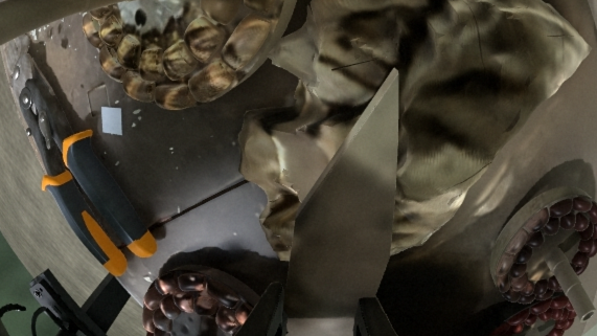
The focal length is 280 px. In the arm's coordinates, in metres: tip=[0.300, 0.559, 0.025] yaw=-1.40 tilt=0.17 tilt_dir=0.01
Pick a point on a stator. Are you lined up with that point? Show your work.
Stator: at (532, 237)
Going straight down, the gripper lands at: (320, 212)
Gap right in the image ≈ 0.162 m
Gap up in the image ≈ -0.026 m
Image right, in the arm's axes = (cos(yaw), sin(yaw)) = (cos(-1.40), sin(-1.40)) = (0.170, -0.985)
Image up, in the arm's axes = (-sin(yaw), cos(yaw)) = (0.985, 0.170)
Move = gap right × image right + gap up × image up = 0.162 × (0.170, -0.985) + (-0.026) × (0.985, 0.170) = (0.002, -0.164) m
New position = tip + move = (0.300, 0.559) + (0.002, -0.164) = (0.302, 0.395) m
Length of the move = √(0.002² + (-0.164)²) = 0.164 m
Lined up (within 0.02 m)? 0.164 ≥ 0.02, so no
